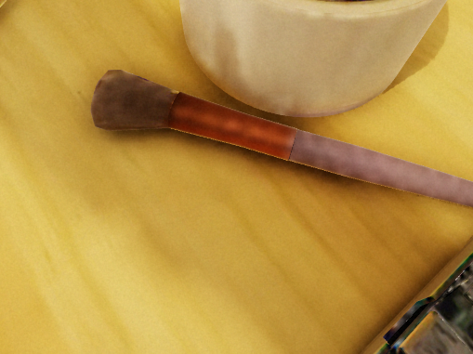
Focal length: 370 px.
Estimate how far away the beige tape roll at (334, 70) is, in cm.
10.5
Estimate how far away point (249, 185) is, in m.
0.116
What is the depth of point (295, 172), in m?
0.118
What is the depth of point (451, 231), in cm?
11.1
